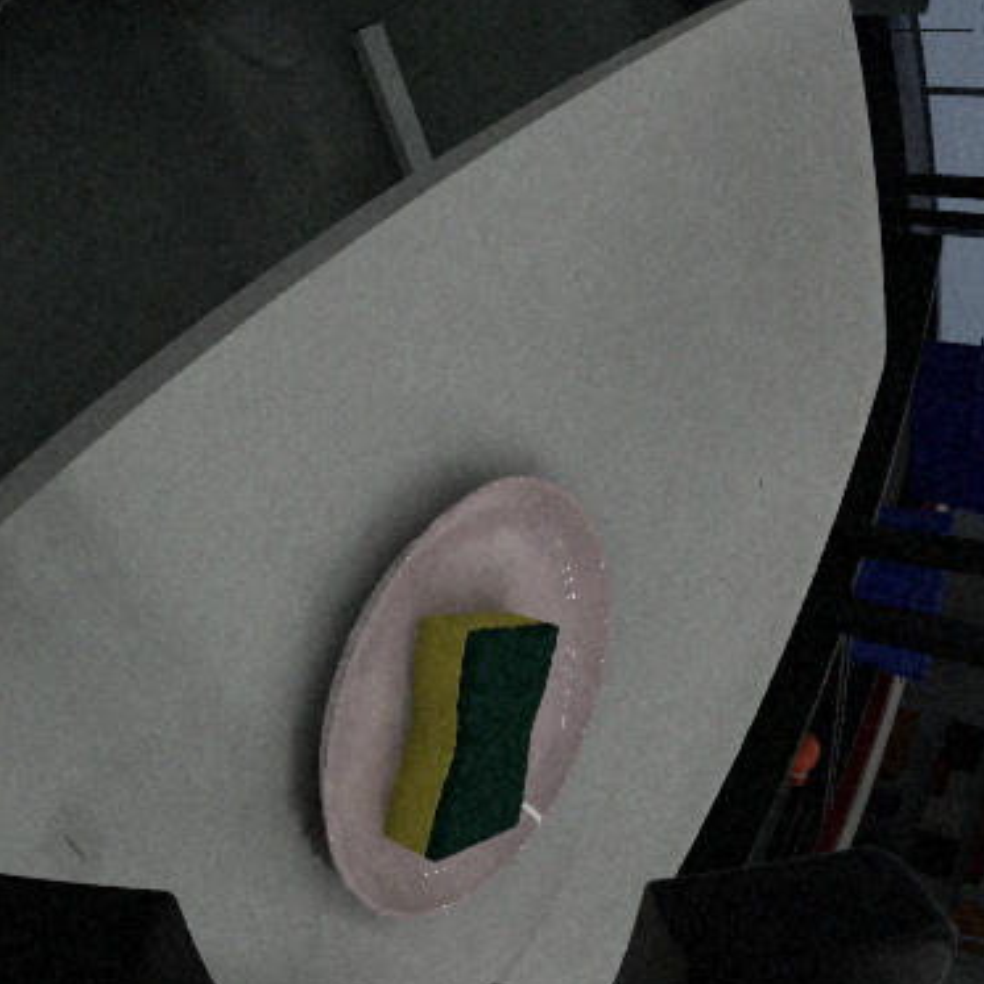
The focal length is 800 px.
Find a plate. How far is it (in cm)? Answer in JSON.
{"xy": [518, 523], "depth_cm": 32.2}
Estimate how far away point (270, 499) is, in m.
0.23
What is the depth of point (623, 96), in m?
0.35
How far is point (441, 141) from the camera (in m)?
1.34
